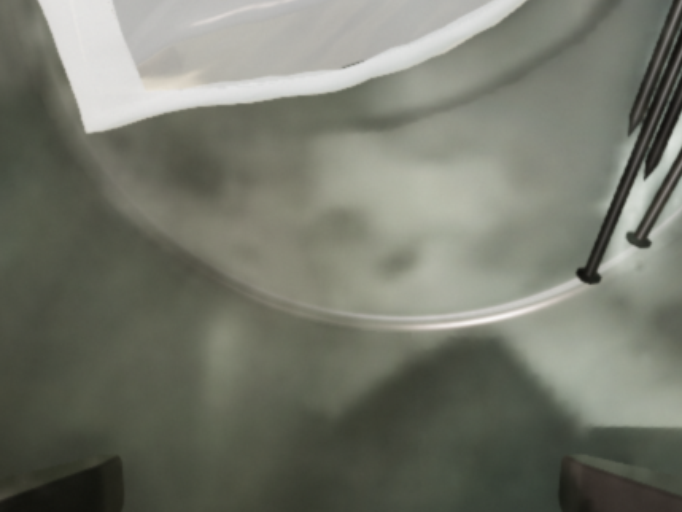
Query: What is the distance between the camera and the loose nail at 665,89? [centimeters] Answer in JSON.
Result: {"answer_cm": 19.7}
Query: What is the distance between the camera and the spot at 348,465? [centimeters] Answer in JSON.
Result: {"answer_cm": 22.6}
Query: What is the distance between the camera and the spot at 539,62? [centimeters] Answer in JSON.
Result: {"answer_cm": 19.9}
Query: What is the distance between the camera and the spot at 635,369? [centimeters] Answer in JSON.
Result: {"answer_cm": 21.8}
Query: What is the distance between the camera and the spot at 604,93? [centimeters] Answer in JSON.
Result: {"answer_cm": 20.2}
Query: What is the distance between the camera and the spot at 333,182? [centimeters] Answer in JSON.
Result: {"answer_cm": 22.0}
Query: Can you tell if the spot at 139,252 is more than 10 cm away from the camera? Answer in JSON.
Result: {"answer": true}
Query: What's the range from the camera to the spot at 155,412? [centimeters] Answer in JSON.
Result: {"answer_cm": 21.8}
